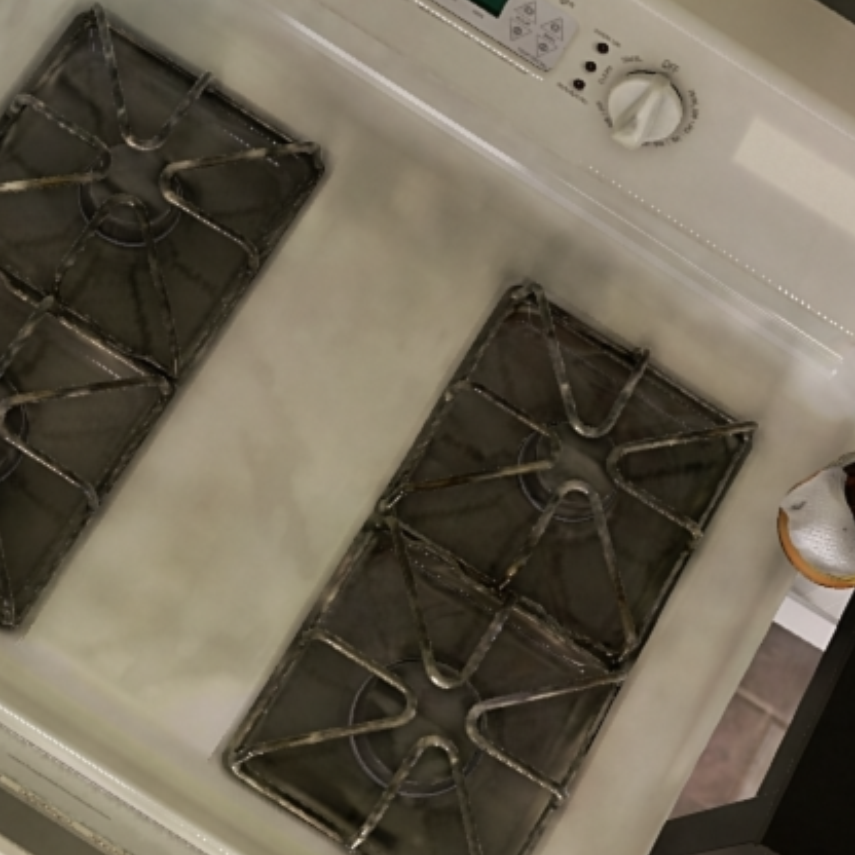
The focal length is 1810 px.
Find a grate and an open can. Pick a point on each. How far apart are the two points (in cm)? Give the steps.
Grate: at (103, 23), depth ≈ 134.2 cm
Open can: at (845, 558), depth ≈ 123.0 cm
Gap in the image plane ≈ 65.0 cm
Depth gap = 134.2 - 123.0 = 11.2 cm
Total distance = sqrt(gap in the image plane^2 + depth gap^2) = sqrt(65.0^2 + 11.2^2) = 66.0 cm
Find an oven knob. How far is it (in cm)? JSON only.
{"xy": [652, 107], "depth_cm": 116.9}
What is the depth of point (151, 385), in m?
1.322
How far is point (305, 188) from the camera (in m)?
1.375
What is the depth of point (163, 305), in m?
1.296
